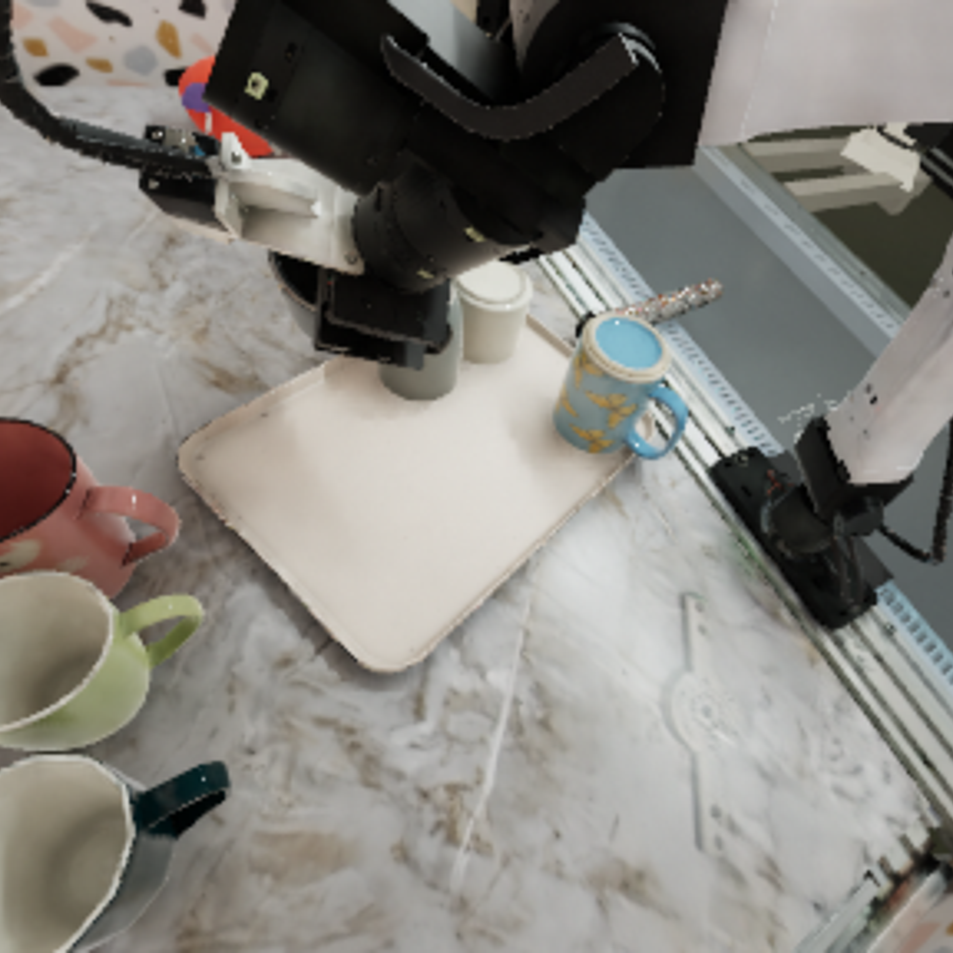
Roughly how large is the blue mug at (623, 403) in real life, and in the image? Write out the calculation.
True size ≈ 13.1 cm
Opposite edges: (607, 453), (650, 324)
Apparent size = √((650 − 607)² + (453 − 324)²) = 136 px
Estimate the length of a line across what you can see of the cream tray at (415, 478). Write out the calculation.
True size ≈ 26.9 cm
Opposite edges: (327, 361), (520, 565)
Apparent size = √((520 − 327)² + (565 − 361)²) = 281 px
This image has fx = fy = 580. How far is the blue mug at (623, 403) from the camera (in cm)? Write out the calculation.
Distance = focal length × true size ÷ apparent size = 580 × 13.1 ÷ 136 = 55.9 cm
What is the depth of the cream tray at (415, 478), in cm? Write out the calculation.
Distance = focal length × true size ÷ apparent size = 580 × 26.9 ÷ 281 = 55.5 cm
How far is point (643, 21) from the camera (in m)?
0.18
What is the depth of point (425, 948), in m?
0.35
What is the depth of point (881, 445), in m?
0.42
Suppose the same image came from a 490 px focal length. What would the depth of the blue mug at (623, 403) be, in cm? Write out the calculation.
Distance = focal length × true size ÷ apparent size = 490 × 13.1 ÷ 136 = 47.2 cm
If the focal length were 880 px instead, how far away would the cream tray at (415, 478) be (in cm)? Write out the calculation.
Distance = focal length × true size ÷ apparent size = 880 × 26.9 ÷ 281 = 84.2 cm
